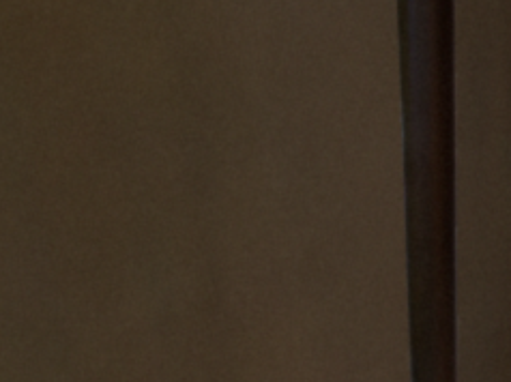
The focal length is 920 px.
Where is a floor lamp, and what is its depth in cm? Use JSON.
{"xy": [419, 7], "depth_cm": 24.7}
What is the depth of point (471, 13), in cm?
56.3
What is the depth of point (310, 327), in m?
0.57
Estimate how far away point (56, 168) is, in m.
0.43
